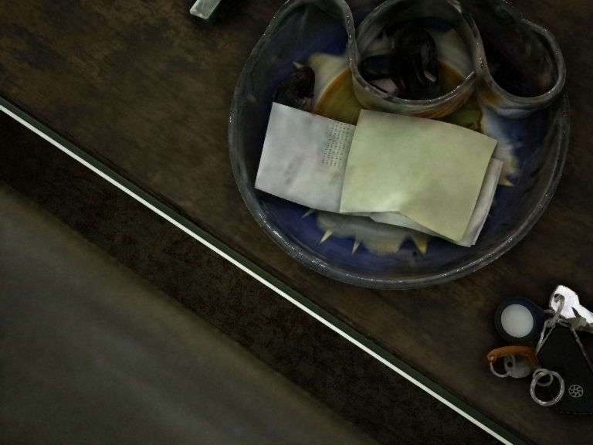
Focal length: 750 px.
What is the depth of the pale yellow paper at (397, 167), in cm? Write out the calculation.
Real span ≈ 11.2 cm
Opposite edges: (348, 155), (480, 189)
Span in the image = √((480 - 348)² + (189 - 155)²) = 136 px
Depth = focal length × real span / span in the image = 750 × 11.2 / 136 = 61.8 cm
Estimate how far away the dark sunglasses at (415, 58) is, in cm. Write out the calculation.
Real span ≈ 6.2 cm
Opposite edges: (410, 23), (421, 92)
Span in the image = √((421 - 410)² + (92 - 23)²) = 70 px
Depth = focal length × real span / span in the image = 750 × 6.2 / 70 = 66.4 cm
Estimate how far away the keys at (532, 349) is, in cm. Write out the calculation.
Real span ≈ 6.6 cm
Opposite edges: (494, 349), (584, 349)
Span in the image = 584 - 494 = 90 px
Depth = focal length × real span / span in the image = 750 × 6.6 / 90 = 55.0 cm
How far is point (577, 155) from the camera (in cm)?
62.1
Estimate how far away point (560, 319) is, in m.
0.56
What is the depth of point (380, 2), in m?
0.66
